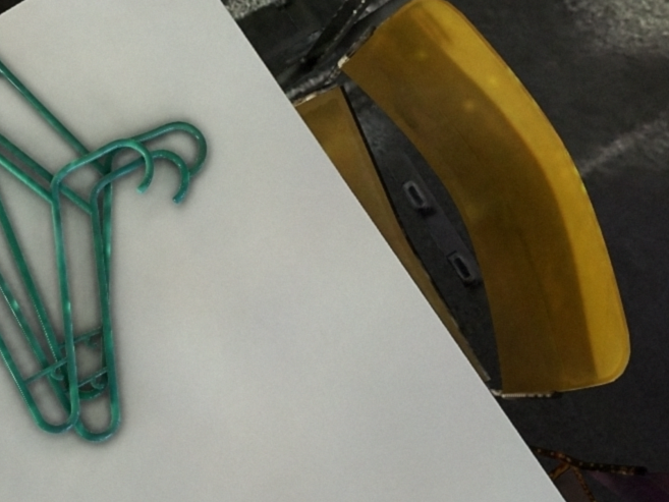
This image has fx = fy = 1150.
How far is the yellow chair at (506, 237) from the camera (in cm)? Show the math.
Actual size: about 48.9 cm
Edge pixels: (364, 31), (607, 382)
Apparent size = sqrt((607 - 364)^2 + (382 - 31)^2) = 427 px
Depth = focal length * actual size / apparent size = 1150 * 48.9 / 427 = 131.7 cm
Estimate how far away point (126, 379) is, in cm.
118.4
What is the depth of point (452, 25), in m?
1.284
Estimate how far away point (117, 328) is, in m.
1.193
